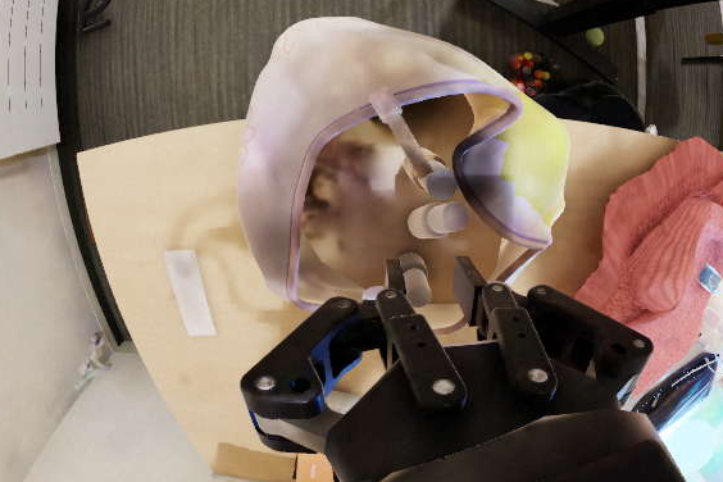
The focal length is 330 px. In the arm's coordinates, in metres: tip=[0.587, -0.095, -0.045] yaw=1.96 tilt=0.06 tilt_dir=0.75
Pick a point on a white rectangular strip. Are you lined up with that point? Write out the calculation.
White rectangular strip: at (189, 308)
Going straight down, the gripper lands at: (414, 240)
Offset right in the image ≈ -0.210 m
Offset up in the image ≈ -0.082 m
Image right, in the arm's axes = (cos(yaw), sin(yaw)) = (cos(1.96), sin(1.96)) = (-0.379, 0.925)
Image up, in the arm's axes = (-sin(yaw), cos(yaw)) = (-0.925, -0.379)
Move = offset right × image right + offset up × image up = -0.210 × (-0.379, 0.925) + (-0.082) × (-0.925, -0.379) = (0.155, -0.163) m
Target = tip + move = (0.587, -0.095) + (0.155, -0.163) = (0.742, -0.258) m
Distance to move = √(0.155² + (-0.163)²) = 0.225 m
Lined up (within 0.02 m)? 0.225 ≥ 0.02, so no
